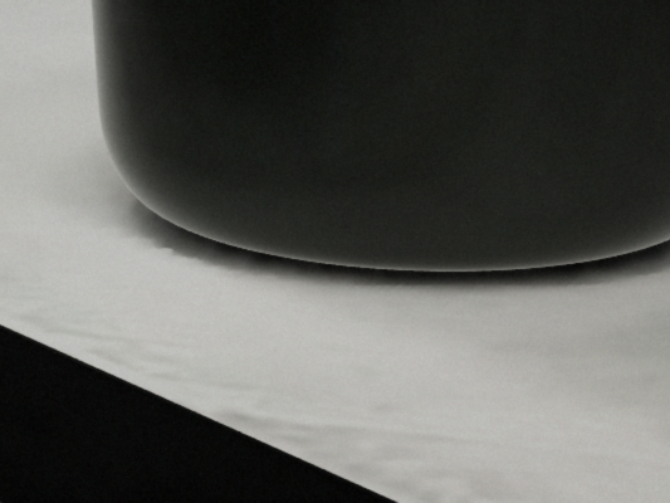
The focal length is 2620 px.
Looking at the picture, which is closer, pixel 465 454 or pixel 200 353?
pixel 465 454

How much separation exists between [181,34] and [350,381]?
7.7 cm

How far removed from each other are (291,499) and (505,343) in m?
0.06

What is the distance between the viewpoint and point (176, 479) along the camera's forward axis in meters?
0.37

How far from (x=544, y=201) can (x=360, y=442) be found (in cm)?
8.0

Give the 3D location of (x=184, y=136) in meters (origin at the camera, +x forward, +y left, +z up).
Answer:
(0.435, 0.025, 0.019)

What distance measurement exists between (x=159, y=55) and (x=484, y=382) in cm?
8.9

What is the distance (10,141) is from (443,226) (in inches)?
5.22

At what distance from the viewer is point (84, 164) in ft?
1.67

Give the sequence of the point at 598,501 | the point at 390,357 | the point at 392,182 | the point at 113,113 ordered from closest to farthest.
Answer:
the point at 598,501 < the point at 390,357 < the point at 392,182 < the point at 113,113

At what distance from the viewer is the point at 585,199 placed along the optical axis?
426 millimetres

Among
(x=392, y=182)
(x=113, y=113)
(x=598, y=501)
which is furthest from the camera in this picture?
(x=113, y=113)

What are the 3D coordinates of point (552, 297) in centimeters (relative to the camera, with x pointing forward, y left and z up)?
(42.7, -3.5, -0.7)

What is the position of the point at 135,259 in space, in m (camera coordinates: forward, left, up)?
(0.444, 0.034, -0.001)

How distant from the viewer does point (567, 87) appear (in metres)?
0.42

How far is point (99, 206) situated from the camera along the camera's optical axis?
477mm

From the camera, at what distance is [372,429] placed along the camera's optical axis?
1.191ft

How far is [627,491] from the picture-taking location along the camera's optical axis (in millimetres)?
342

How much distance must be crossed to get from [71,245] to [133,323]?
0.05m

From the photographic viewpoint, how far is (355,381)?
1.257 feet

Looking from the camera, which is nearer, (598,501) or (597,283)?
(598,501)

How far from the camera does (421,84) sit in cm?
41.5

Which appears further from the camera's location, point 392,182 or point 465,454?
point 392,182
